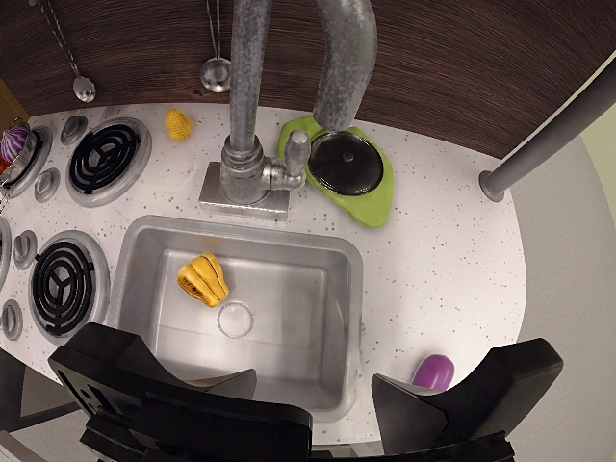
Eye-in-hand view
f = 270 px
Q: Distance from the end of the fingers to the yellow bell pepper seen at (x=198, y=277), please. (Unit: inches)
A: 6.7 inches
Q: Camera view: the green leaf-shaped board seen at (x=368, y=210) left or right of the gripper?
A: right
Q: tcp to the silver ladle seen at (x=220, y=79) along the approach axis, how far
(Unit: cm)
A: 20.0 centimeters
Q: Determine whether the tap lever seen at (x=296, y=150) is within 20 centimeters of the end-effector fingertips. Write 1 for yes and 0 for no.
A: 1
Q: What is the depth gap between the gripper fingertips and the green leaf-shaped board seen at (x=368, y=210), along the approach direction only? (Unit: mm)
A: 169 millimeters
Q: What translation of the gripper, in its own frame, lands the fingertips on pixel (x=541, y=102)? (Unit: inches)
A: right 11.8 inches, up 8.4 inches, forward 7.5 inches
